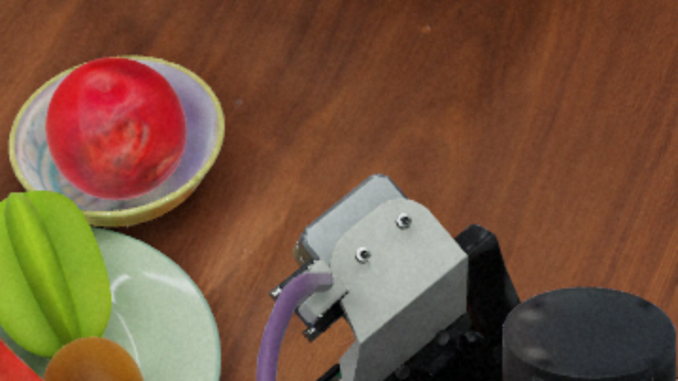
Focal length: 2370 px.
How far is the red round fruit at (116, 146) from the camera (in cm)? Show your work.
Actual size ≈ 7.8 cm
Opposite edges: (116, 56), (116, 199)
Apparent size = 199 − 56 = 143 px
Depth = focal length × actual size ÷ apparent size = 2370 × 7.8 ÷ 143 = 129.3 cm
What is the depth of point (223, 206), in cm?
131.6
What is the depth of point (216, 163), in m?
1.34
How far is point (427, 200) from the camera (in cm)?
130.1
